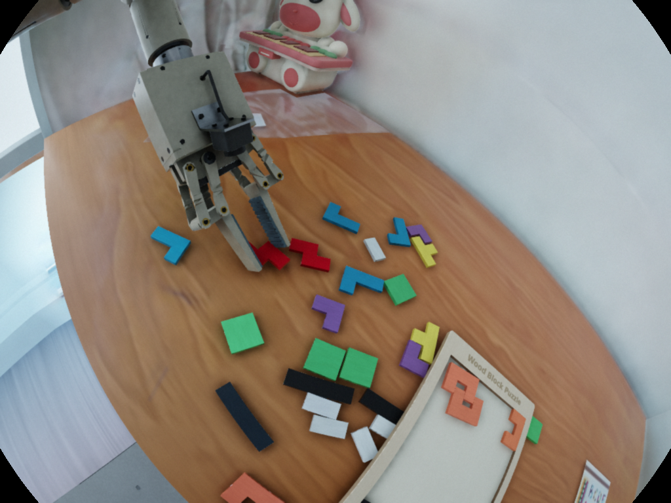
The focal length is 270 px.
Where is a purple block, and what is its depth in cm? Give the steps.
Pixel: (334, 322)
Opposite edges: (311, 308), (341, 318)
Size in pixels = sqrt((341 - 311)^2 + (318 - 308)^2) = 32 px
Real size ≈ 3.0 cm
Distance from the camera = focal length * real size / size in pixels = 270 * 3.0 / 32 = 25.3 cm
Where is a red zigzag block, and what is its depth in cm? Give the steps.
Pixel: (311, 254)
Opposite edges: (289, 250), (330, 260)
Size in pixels = sqrt((330 - 289)^2 + (260 - 250)^2) = 42 px
Real size ≈ 4.4 cm
Distance from the camera = focal length * real size / size in pixels = 270 * 4.4 / 42 = 28.3 cm
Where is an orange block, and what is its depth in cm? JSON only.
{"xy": [474, 417], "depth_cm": 21.2}
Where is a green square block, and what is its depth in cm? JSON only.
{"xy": [243, 335], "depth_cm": 21.0}
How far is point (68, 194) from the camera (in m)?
0.223
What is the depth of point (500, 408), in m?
0.230
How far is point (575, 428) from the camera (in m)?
0.233
